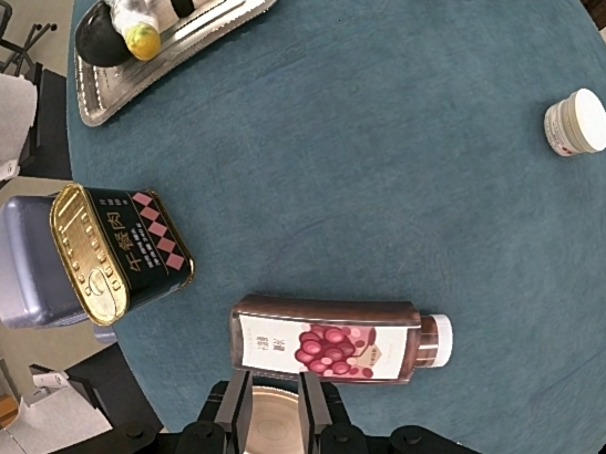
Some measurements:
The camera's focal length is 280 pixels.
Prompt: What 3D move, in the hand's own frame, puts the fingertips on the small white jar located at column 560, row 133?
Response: right by 9.4 inches, up by 5.5 inches, forward by 1.7 inches

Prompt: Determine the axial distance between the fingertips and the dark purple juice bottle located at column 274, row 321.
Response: 3.3 inches

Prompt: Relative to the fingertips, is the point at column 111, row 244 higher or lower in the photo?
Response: higher

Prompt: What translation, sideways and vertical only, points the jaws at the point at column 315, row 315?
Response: right by 1.0 inches, up by 0.4 inches

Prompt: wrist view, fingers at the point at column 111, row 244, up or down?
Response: up

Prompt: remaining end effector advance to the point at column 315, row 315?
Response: 3.2 inches

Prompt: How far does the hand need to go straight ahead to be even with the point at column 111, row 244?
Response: 2.3 inches

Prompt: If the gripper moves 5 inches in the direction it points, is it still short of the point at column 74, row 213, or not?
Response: no

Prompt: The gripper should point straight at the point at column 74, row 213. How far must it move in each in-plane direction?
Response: left by 5.6 inches, up by 2.9 inches

